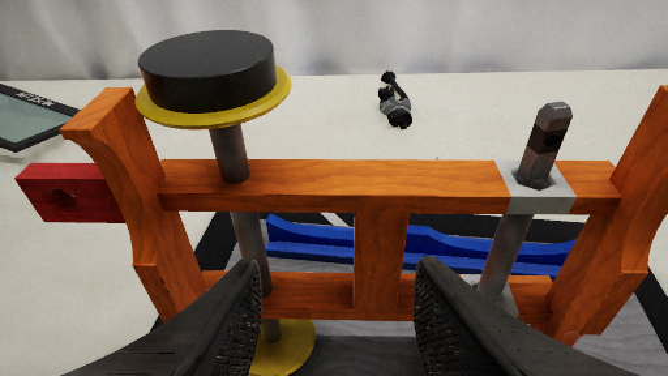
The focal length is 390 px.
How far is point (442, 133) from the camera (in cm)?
39.4
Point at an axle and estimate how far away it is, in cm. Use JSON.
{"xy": [552, 112], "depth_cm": 11.2}
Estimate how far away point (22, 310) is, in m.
0.246
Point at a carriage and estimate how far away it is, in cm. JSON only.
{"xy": [633, 204], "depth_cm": 11.6}
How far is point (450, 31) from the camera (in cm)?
48.7
